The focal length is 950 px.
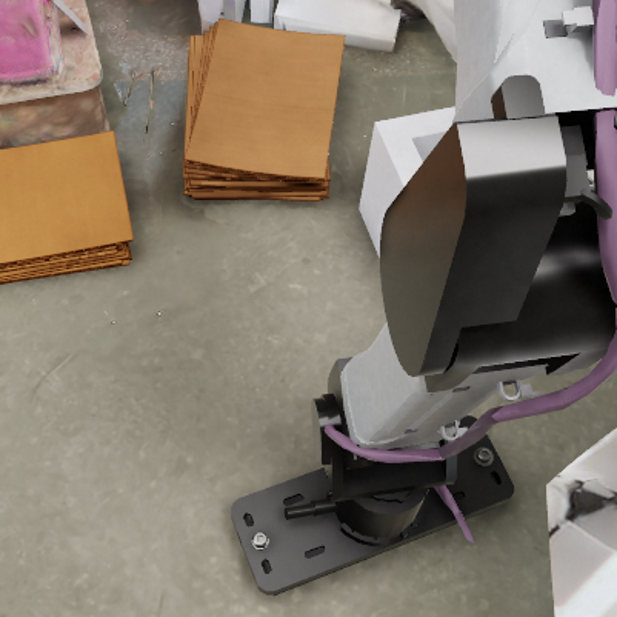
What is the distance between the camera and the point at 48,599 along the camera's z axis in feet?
2.15

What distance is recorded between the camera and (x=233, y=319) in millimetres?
779

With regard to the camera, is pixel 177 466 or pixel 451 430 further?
pixel 177 466

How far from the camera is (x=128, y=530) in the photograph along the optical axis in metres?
0.68

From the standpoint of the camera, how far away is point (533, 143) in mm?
260

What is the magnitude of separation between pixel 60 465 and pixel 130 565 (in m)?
0.09

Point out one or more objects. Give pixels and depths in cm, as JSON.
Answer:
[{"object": "pink tape dispenser", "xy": [0, 48], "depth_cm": 76.6}]

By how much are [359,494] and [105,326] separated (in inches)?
10.85

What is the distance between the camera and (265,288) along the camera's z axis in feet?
2.61

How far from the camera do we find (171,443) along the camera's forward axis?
72.0cm

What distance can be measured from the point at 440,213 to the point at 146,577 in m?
0.47

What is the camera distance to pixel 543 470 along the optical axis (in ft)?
2.39

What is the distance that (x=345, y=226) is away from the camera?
0.83m

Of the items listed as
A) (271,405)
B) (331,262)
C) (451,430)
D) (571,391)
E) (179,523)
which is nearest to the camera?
(571,391)

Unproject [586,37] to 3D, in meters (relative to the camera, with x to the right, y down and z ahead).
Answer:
(0.080, -0.078, 0.271)

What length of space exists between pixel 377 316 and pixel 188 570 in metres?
0.26

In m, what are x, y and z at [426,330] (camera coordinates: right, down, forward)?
(0.039, 0.007, 0.315)

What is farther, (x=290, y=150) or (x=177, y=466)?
(x=290, y=150)
